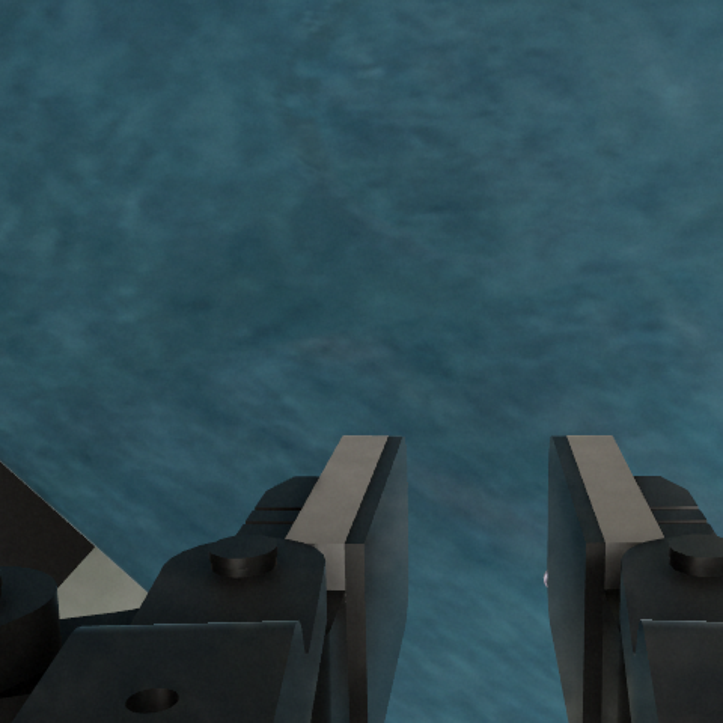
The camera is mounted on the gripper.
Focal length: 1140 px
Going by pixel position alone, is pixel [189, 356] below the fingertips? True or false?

False.

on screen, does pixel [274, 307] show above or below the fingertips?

Pixel [274, 307] appears above the fingertips in the image.

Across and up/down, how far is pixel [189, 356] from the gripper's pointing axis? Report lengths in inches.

Shift 2.8 inches to the left and 0.4 inches down.

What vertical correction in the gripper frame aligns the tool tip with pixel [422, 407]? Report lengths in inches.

Go 1.0 inches down.

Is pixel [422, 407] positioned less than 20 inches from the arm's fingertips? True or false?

true

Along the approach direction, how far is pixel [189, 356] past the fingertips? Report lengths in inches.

About 6.3 inches, forward only.

